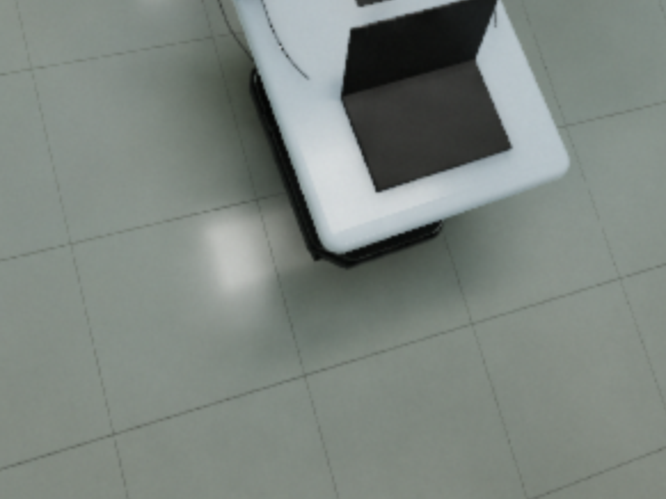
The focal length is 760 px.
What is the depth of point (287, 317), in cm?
247.9
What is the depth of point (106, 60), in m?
2.552
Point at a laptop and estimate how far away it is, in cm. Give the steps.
Position in the image: (413, 78)
Edge pixels: (412, 11), (452, 169)
Span in the image = √((452 − 412)² + (169 − 11)²) = 163 px
Actual span ≈ 40.8 cm
Distance = focal length × actual span ÷ span in the image = 760 × 40.8 ÷ 163 = 190.2 cm
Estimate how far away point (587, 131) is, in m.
2.890
